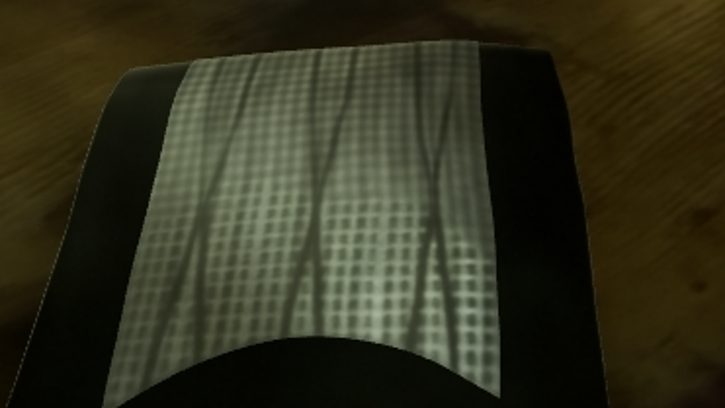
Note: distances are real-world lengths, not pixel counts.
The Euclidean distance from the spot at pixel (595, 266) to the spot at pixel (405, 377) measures 6.5 cm.
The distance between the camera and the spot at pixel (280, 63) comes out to 23.7 cm.
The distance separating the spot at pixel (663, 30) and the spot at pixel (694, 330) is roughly 9.7 cm.
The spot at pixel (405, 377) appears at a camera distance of 17.6 cm.
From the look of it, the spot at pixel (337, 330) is 18.3 cm from the camera.
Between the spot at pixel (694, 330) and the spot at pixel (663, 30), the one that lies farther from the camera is the spot at pixel (663, 30).
